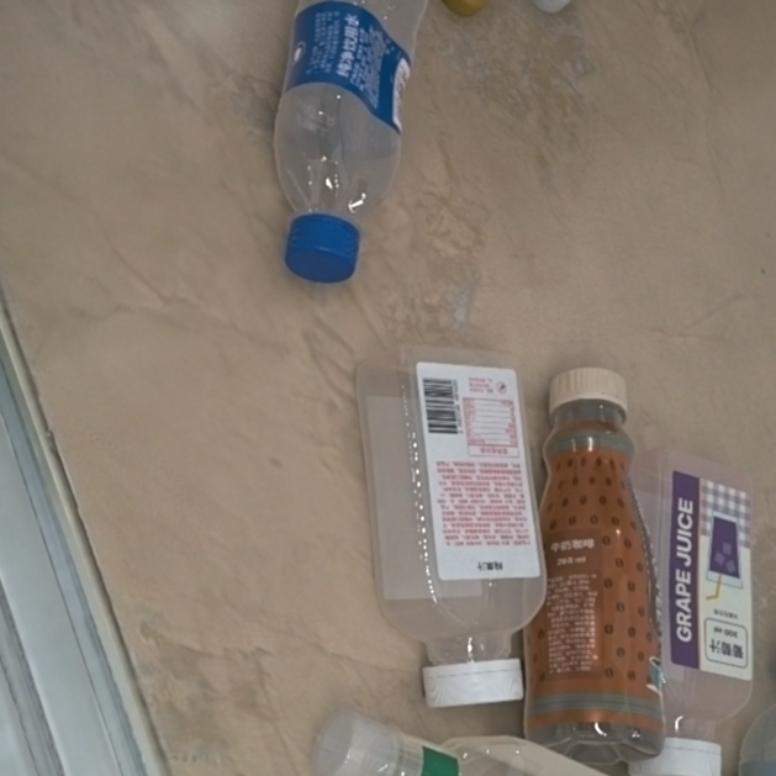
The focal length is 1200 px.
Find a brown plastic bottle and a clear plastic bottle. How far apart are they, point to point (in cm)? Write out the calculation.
Brown plastic bottle: at (598, 534), depth ≈ 51.5 cm
Clear plastic bottle: at (321, 172), depth ≈ 49.3 cm
Difference in the image plane ≈ 19.2 cm
Depth difference = 51.5 - 49.3 = 2.2 cm
Distance = sqrt(difference in the image plane^2 + depth difference^2) = sqrt(19.2^2 + 2.2^2) = 19.3 cm
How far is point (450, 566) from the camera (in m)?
0.484
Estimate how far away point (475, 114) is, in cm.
60.1
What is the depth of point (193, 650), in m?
0.465
